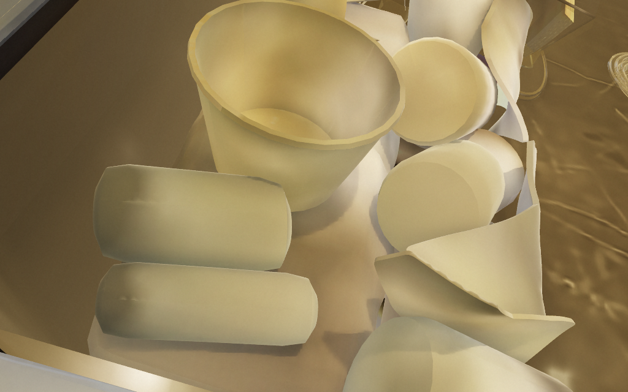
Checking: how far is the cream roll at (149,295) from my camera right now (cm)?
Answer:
about 15.2 centimetres
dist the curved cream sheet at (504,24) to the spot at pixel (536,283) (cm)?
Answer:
about 16.6 centimetres
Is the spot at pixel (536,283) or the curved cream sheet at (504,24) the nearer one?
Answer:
the spot at pixel (536,283)
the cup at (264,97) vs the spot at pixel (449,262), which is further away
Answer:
the cup at (264,97)
